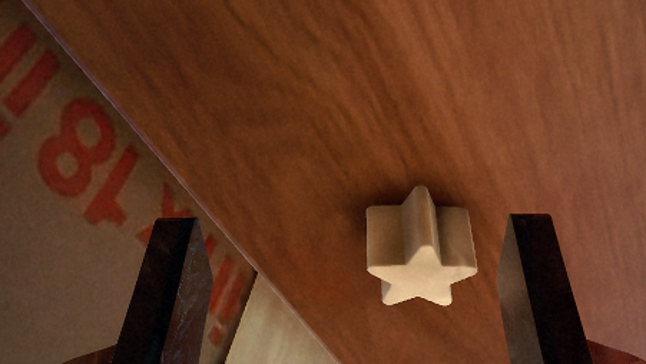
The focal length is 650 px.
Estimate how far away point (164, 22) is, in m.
0.17
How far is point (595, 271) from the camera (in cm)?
25.2
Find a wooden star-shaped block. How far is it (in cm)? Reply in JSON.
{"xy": [427, 261], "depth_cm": 20.3}
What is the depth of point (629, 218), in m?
0.23
